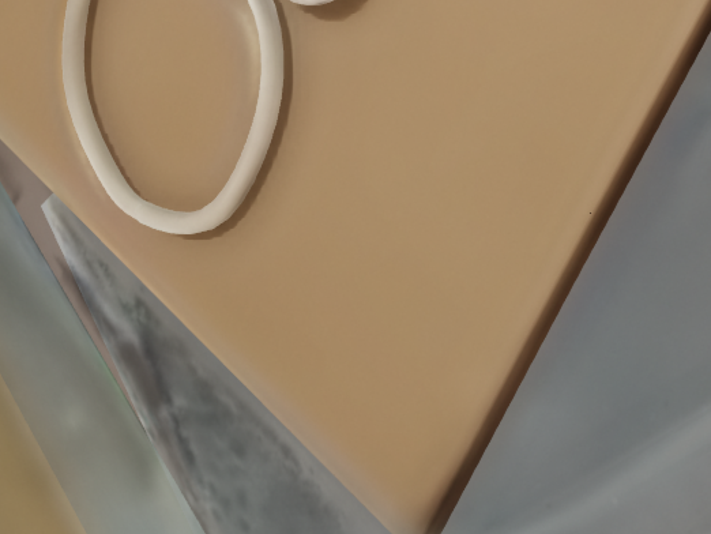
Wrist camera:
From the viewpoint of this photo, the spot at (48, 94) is 26.1 cm away.
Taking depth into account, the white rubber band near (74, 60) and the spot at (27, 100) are 1.9 cm apart.
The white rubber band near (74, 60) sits 24.9 cm from the camera.
